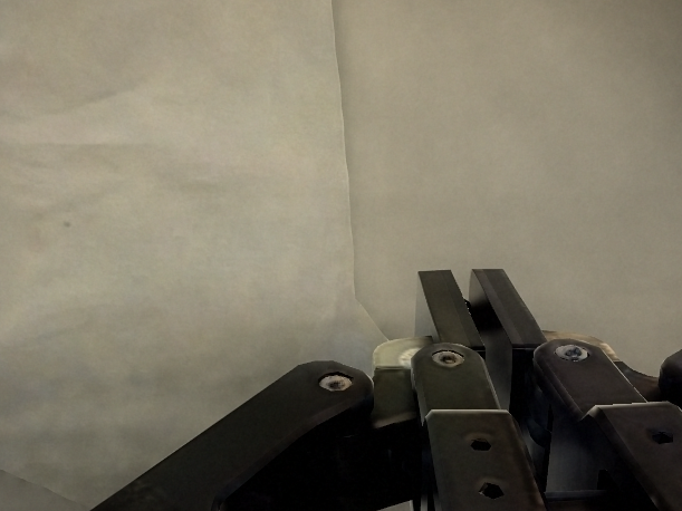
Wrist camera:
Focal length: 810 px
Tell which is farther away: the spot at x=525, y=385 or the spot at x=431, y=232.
the spot at x=431, y=232
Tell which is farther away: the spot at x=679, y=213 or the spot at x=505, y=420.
the spot at x=679, y=213
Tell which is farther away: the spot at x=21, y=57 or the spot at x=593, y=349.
the spot at x=21, y=57
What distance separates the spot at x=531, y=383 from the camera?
approx. 0.131 metres
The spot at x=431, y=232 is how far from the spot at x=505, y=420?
approx. 0.116 metres
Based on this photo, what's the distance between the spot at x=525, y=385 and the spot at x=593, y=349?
approx. 0.014 metres
